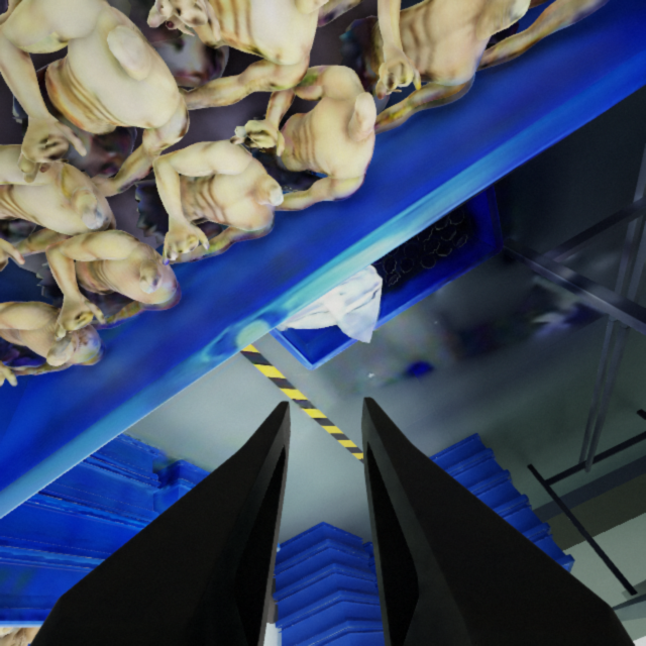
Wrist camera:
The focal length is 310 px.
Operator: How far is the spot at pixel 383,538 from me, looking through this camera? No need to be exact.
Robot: Close to 8 centimeters.
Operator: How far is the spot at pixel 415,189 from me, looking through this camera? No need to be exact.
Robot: Close to 20 centimeters.
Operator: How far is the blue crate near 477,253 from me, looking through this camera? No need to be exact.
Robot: Close to 86 centimeters.
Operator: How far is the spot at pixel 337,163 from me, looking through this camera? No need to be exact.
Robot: Close to 20 centimeters.
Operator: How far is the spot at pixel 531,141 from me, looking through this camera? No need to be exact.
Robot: Close to 18 centimeters.
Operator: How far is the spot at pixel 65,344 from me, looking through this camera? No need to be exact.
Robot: Close to 22 centimeters.
